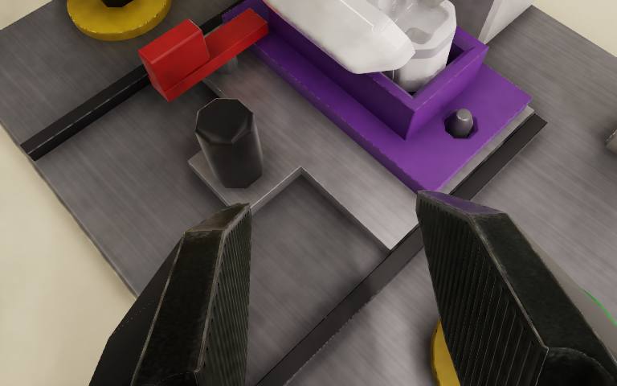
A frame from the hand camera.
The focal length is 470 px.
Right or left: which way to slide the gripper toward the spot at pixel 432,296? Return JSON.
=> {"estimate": "right"}
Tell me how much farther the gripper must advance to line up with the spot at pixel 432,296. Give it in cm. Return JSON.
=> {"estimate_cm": 1.8}
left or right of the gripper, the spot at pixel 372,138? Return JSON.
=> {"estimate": "right"}
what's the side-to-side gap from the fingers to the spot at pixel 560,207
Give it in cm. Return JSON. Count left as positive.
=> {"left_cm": -8.0}
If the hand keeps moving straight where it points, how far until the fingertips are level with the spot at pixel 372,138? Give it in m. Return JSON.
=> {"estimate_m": 0.052}
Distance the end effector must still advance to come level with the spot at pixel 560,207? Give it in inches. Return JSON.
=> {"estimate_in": 1.6}
